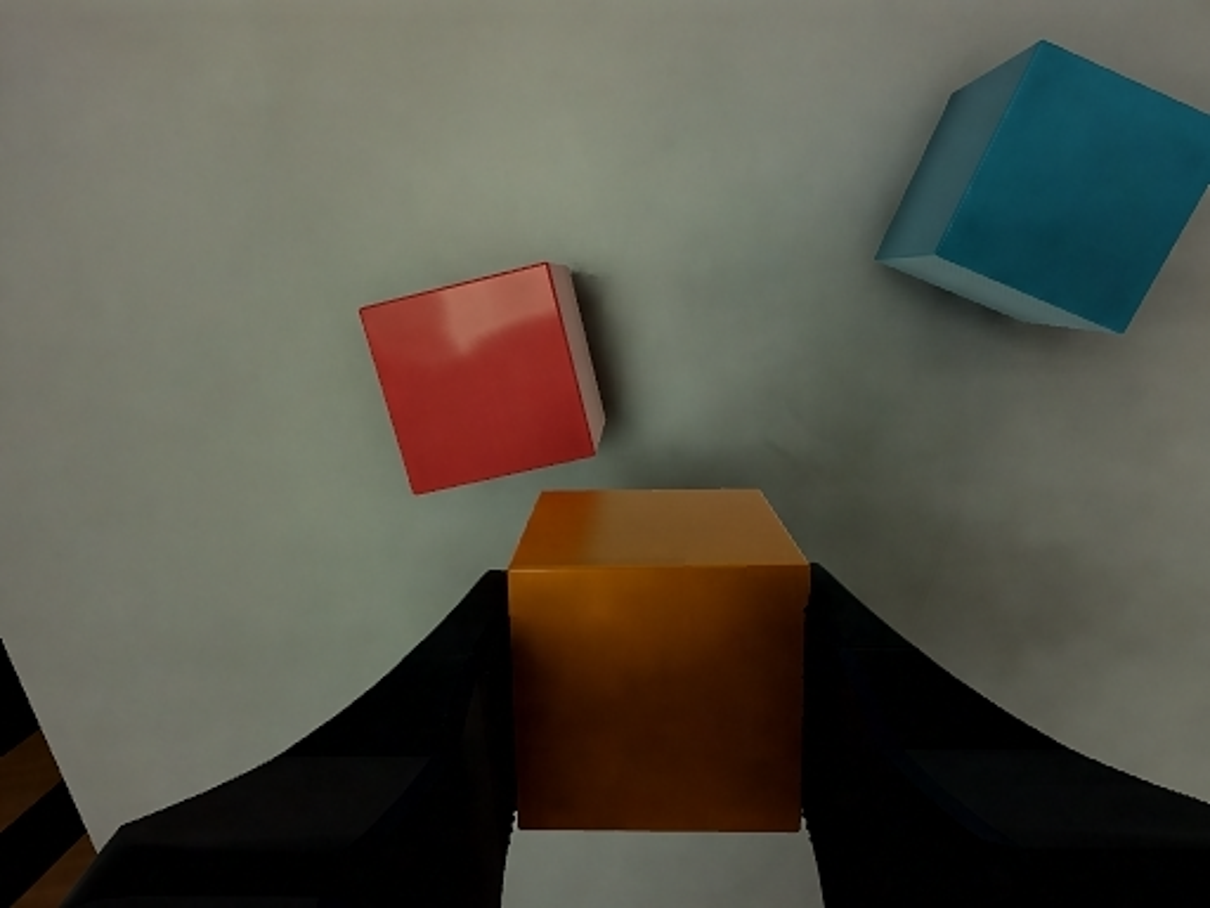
- Compare the depth of the red block at (528, 377) and the orange block at (641, 644); which is closer to the camera? Answer in a sentence.
- Of the red block at (528, 377) and the orange block at (641, 644), nearest the camera position is the orange block.
- How far should the jaws open to grab the orange block at (641, 644)? No need to be exact. Answer in a sentence.
- The real width of the orange block at (641, 644) is roughly 0.04 metres.
- What's the actual width across the red block at (528, 377)? No need to be exact. Answer in a sentence.
- The estimated width of the red block at (528, 377) is 0.05 metres.
- What's the distance between the blue block at (1029, 157) and the orange block at (641, 644)? No need to be exact. Answer in a sentence.
- The 3D distance between the blue block at (1029, 157) and the orange block at (641, 644) comes to 0.11 metres.
